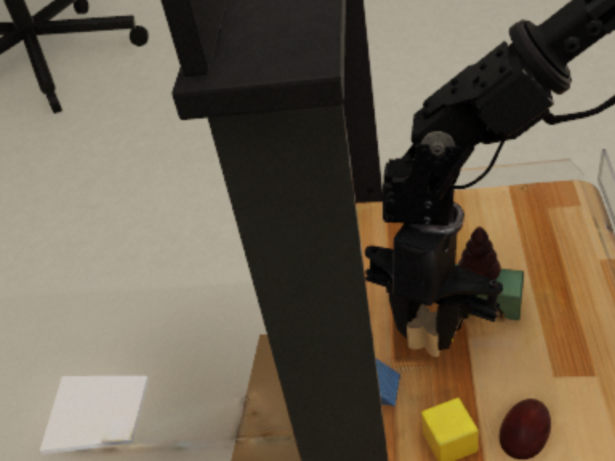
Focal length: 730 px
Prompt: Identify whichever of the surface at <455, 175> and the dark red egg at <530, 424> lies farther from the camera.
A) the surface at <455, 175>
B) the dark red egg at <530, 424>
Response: B)

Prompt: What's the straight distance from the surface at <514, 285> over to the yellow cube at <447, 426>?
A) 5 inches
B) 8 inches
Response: A)

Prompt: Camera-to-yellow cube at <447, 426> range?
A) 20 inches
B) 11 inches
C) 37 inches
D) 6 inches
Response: A)

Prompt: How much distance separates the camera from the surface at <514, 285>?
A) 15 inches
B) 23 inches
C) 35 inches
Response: B)

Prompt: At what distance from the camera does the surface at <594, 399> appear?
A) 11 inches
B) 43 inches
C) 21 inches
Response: C)

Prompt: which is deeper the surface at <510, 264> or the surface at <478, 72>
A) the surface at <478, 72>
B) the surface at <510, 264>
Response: B)

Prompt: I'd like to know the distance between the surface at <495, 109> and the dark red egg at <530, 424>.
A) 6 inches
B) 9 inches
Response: B)

